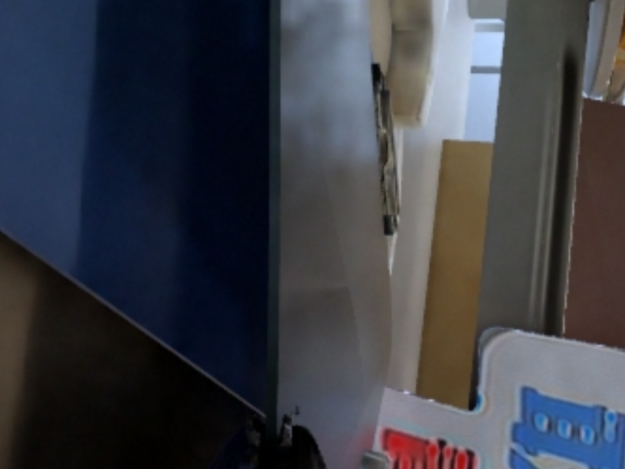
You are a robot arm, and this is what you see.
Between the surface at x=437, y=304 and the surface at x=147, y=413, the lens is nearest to the surface at x=147, y=413.
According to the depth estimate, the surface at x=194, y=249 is 0.179 m from the camera.
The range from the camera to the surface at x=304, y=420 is 0.123 m.
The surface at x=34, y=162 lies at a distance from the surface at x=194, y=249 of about 0.068 m.
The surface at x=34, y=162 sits 0.115 m from the camera.
